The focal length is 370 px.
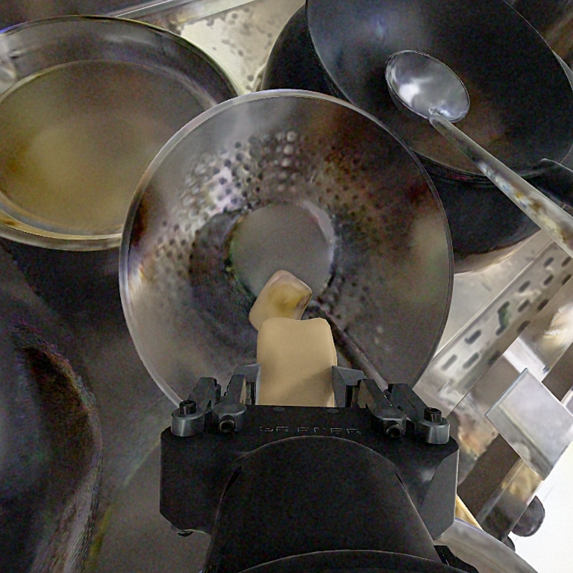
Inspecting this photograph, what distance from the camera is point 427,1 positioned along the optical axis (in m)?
0.496

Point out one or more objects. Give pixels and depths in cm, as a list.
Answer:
- steel ladle (445, 98): 49.2 cm

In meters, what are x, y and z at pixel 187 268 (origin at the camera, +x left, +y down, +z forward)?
(0.092, -0.017, 0.343)

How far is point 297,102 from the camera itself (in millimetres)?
305

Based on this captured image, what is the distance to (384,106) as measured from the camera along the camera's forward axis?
48.3cm

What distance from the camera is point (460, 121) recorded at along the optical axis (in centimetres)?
49.6

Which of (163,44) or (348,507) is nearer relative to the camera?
(348,507)

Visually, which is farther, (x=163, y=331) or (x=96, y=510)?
(x=96, y=510)

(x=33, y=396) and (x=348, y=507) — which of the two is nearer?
(x=348, y=507)

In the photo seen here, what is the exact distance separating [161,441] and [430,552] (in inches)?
3.12

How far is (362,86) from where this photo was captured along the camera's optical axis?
0.472m

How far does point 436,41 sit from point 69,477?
651 mm

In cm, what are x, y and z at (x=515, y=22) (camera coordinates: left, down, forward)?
(-30.3, -34.8, 48.7)

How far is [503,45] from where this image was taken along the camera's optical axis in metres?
0.496

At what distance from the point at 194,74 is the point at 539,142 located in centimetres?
42.3

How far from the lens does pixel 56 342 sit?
0.329 metres

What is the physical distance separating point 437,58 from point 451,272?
34.5 cm

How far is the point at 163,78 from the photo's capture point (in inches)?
18.51
